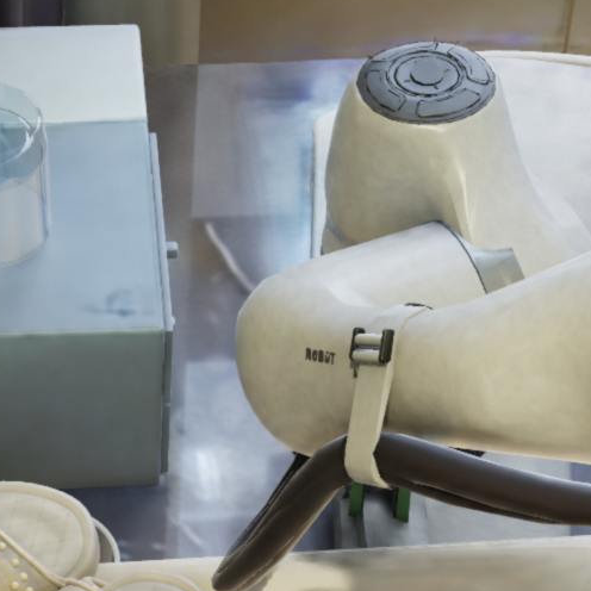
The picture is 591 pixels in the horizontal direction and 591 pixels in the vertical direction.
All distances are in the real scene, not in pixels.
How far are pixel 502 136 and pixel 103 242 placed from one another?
34.7cm

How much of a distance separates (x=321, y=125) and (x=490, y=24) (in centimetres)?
44.4

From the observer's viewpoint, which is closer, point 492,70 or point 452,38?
point 492,70

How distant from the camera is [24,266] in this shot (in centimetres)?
184.0

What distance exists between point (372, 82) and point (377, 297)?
116 millimetres

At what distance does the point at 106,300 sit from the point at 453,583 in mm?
263

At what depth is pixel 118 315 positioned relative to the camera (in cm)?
181.9

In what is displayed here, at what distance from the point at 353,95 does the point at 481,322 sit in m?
0.22

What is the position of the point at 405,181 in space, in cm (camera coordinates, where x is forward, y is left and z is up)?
(158.7, -5.4, 5.5)

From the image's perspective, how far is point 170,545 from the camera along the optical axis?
1.89 metres

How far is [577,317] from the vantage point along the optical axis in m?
1.36

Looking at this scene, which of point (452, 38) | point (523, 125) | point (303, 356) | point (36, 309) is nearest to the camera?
point (303, 356)

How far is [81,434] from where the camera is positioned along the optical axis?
1.87 m

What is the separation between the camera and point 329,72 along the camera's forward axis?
2163 mm

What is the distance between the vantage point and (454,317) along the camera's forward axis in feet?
4.67

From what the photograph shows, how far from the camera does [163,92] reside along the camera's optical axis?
2142 millimetres

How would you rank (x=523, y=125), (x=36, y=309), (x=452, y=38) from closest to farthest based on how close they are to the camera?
(x=36, y=309) → (x=523, y=125) → (x=452, y=38)

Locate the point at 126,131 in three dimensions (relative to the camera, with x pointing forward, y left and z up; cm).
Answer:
(191.7, 9.9, 9.6)

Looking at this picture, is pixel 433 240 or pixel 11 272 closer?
pixel 433 240

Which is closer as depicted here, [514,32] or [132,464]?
[132,464]

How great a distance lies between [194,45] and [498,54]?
1.322ft

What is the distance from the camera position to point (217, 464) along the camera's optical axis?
6.332 feet

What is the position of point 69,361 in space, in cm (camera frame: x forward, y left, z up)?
(182.6, 12.6, -3.7)
